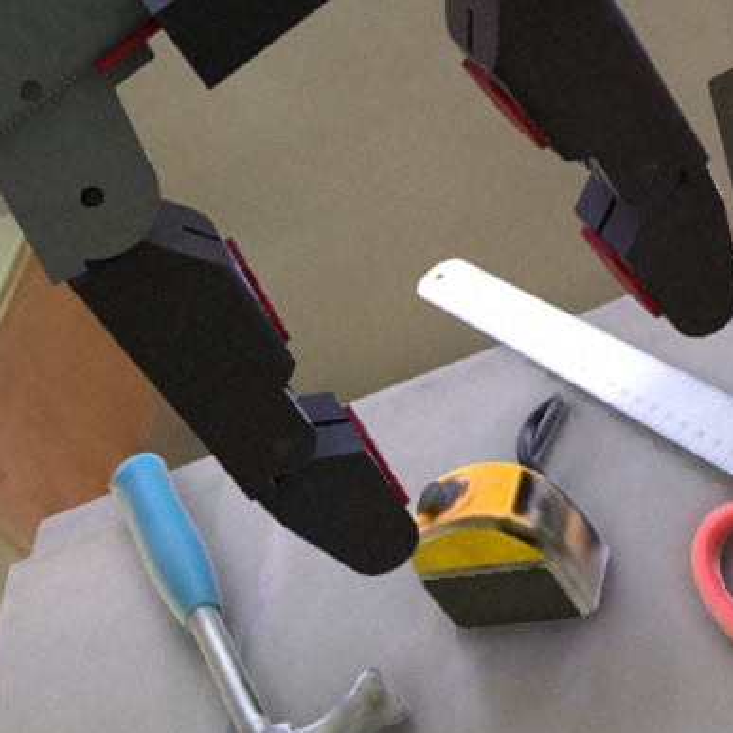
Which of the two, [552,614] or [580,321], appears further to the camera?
[580,321]

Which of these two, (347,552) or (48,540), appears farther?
(48,540)

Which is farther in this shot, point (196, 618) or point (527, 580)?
point (196, 618)

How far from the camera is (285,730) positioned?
548mm

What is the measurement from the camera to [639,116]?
424 millimetres

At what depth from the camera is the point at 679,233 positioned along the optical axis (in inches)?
17.68

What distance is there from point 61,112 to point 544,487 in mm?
231

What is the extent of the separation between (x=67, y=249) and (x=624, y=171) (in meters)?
0.158

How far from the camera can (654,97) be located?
0.423m

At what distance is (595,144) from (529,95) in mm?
27

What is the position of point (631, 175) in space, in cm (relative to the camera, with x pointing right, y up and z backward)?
(7.6, 5.5, -43.3)

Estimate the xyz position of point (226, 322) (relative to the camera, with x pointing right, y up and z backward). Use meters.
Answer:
(-0.038, 0.012, -0.416)

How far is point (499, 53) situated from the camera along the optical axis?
0.403m

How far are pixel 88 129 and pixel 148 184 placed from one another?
0.069 feet

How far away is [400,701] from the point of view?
0.539 metres

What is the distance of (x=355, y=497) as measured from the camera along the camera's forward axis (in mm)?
458

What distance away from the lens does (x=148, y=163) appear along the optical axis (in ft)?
1.273
